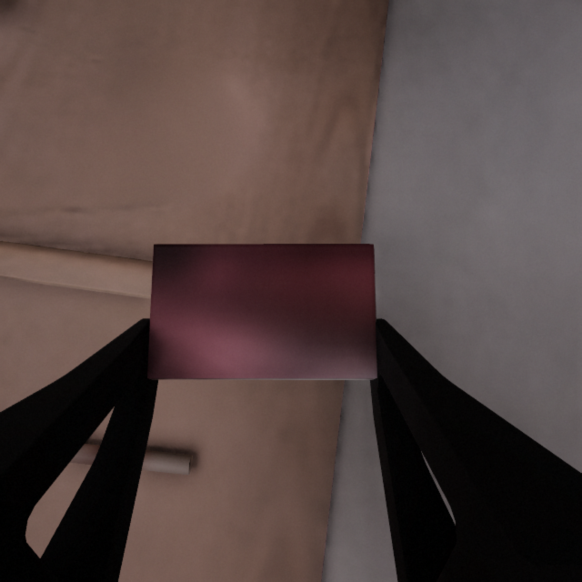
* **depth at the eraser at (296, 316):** 0.114 m.
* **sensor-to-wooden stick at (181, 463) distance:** 0.230 m.
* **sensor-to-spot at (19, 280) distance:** 0.251 m.
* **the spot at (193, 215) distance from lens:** 0.260 m.
